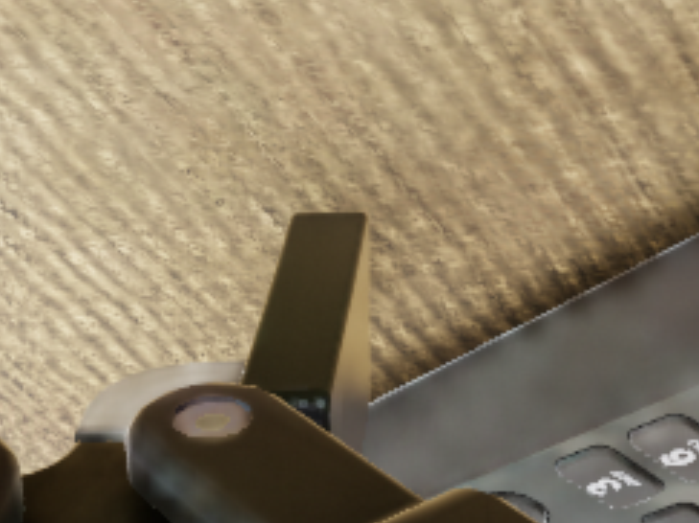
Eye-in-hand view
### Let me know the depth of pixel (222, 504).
roughly 10.5 centimeters

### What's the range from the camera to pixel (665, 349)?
roughly 15.3 centimeters

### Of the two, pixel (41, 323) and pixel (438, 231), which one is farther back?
pixel (41, 323)

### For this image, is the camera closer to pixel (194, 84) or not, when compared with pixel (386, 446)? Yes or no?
yes

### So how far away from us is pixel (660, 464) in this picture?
roughly 16.0 centimeters

